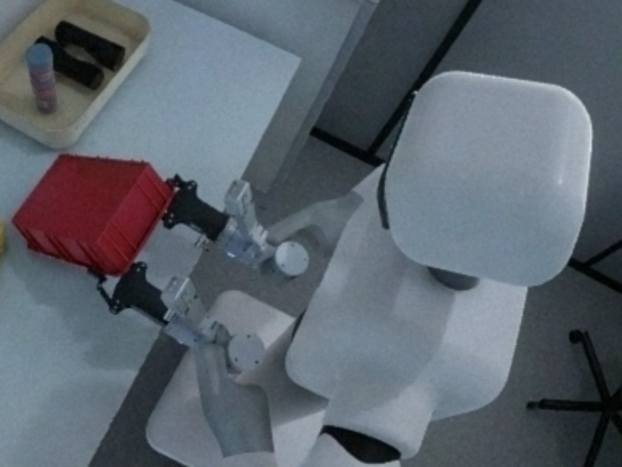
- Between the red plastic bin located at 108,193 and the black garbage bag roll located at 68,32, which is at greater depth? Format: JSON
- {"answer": "black garbage bag roll"}
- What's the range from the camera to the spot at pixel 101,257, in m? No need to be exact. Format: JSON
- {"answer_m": 0.78}
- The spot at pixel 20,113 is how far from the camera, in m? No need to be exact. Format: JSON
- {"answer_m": 0.98}
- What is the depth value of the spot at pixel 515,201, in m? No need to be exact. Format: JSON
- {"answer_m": 0.36}
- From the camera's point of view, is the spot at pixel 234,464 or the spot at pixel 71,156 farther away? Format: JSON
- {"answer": "spot at pixel 71,156"}
